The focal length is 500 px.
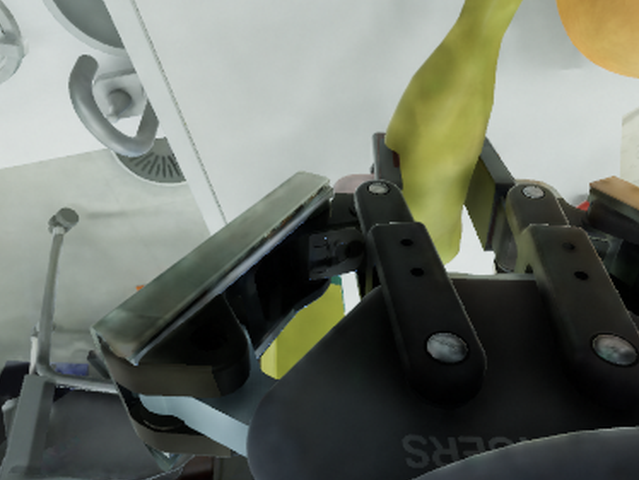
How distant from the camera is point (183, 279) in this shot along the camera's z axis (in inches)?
3.54

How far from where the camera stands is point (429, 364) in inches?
2.87

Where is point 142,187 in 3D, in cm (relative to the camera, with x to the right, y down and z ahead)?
(-43.9, -13.6, 124.4)

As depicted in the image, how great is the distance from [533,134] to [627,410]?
0.563ft

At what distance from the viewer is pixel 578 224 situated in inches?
4.75

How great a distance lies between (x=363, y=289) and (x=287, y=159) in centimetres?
10.7

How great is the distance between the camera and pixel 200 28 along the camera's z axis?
17.5 cm

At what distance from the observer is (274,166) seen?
0.22m

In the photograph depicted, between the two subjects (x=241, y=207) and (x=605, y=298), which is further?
(x=241, y=207)

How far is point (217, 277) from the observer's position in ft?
0.30

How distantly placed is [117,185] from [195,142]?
1121mm

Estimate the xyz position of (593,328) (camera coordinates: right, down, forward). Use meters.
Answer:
(0.043, 0.014, 0.078)

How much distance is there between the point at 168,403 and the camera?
0.298 feet

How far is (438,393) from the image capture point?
7.3 centimetres

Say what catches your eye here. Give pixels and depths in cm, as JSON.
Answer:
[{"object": "yellow banana", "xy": [436, 130], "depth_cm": 13.6}]

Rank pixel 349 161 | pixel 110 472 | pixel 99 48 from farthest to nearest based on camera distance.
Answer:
pixel 110 472 → pixel 99 48 → pixel 349 161

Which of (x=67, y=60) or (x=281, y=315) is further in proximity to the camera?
(x=67, y=60)

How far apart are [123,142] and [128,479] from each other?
86.2 cm
